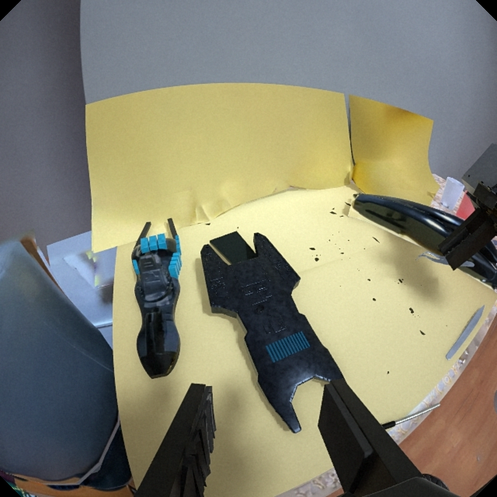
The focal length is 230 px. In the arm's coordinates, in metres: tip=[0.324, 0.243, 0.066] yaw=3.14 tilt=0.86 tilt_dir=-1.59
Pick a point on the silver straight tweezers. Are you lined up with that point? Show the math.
Silver straight tweezers: pixel (471, 322)
Where the gripper would land, going straight down: (257, 430)
Error right in the image ≈ 0.308 m
Error up in the image ≈ 0.070 m
Image right, in the arm's axes = (cos(yaw), sin(yaw)) = (cos(3.14), sin(3.14)) = (-1.000, 0.002)
Image up, in the arm's axes = (-sin(yaw), cos(yaw)) = (-0.002, -1.000)
Move = error right · image right + error up · image up = 0.308 · (-1.000, 0.002) + 0.070 · (-0.002, -1.000) = (-0.308, -0.069) m
Goal = tip + move = (0.324, 0.243) + (-0.308, -0.069) = (0.016, 0.174) m
Length of the move = √((-0.308)² + (-0.069)²) = 0.316 m
Lined up (within 0.02 m)? 0.316 ≥ 0.02, so no
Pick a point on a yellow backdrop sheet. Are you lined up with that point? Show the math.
Yellow backdrop sheet: pixel (165, 146)
Where the gripper would land, going straight down: (257, 430)
Error right in the image ≈ -0.149 m
Error up in the image ≈ 0.361 m
Image right, in the arm's axes = (cos(yaw), sin(yaw)) = (cos(3.14), sin(3.14)) = (-1.000, 0.002)
Image up, in the arm's axes = (-sin(yaw), cos(yaw)) = (-0.002, -1.000)
Move = error right · image right + error up · image up = -0.149 · (-1.000, 0.002) + 0.361 · (-0.002, -1.000) = (0.148, -0.361) m
Goal = tip + move = (0.324, 0.243) + (0.148, -0.361) = (0.472, -0.118) m
Length of the move = √(0.148² + (-0.361)²) = 0.390 m
Lined up (within 0.02 m)? 0.390 ≥ 0.02, so no
